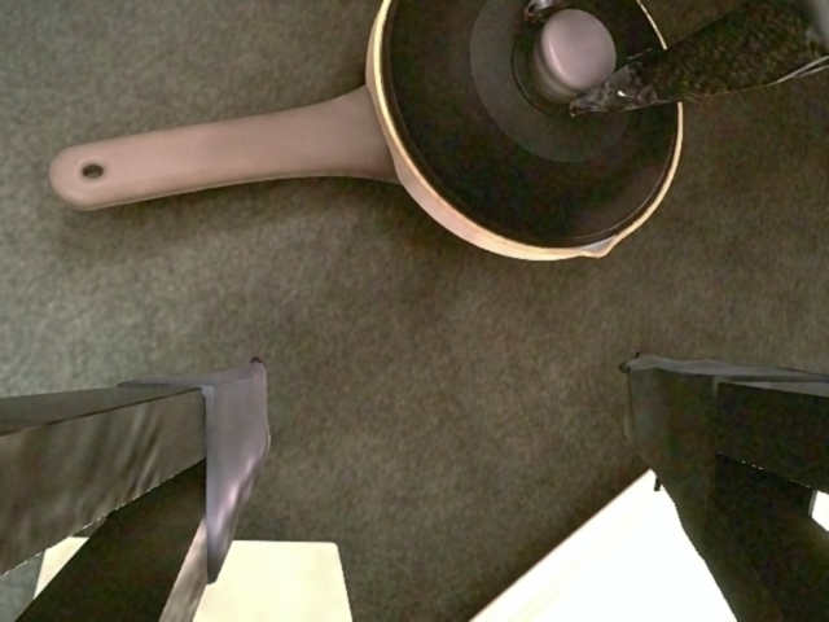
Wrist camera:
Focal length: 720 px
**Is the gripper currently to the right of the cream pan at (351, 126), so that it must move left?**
yep

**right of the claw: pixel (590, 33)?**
yep

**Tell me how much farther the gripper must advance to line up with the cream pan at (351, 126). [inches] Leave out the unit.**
4.9

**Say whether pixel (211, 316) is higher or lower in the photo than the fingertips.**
higher

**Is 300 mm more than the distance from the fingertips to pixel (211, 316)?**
yep

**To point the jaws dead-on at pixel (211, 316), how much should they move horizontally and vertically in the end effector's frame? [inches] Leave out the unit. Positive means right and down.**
[-2.7, 1.2]

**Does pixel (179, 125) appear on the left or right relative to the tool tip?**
left

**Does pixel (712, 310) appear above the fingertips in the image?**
yep

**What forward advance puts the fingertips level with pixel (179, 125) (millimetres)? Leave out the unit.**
135

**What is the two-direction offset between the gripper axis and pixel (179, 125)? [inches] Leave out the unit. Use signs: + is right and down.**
[-3.2, -1.0]

